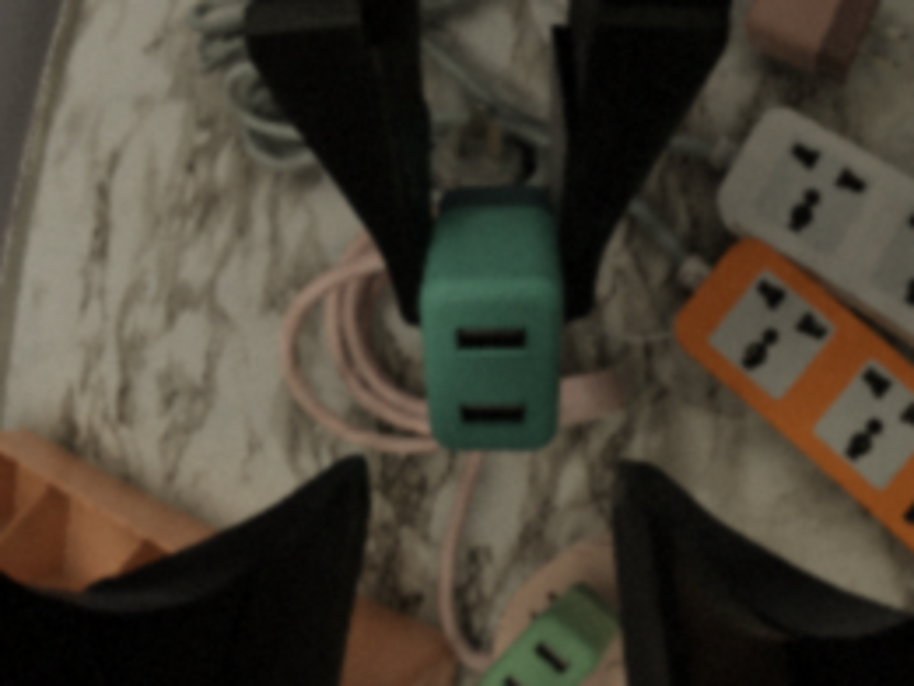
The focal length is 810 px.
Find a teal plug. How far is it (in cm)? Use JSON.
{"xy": [488, 369], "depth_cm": 15.2}
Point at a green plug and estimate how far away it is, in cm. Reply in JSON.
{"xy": [548, 663], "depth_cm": 25.7}
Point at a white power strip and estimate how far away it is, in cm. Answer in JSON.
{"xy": [866, 239], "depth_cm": 26.2}
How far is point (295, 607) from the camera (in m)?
0.101
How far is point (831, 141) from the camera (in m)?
0.265
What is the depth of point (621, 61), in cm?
12.5
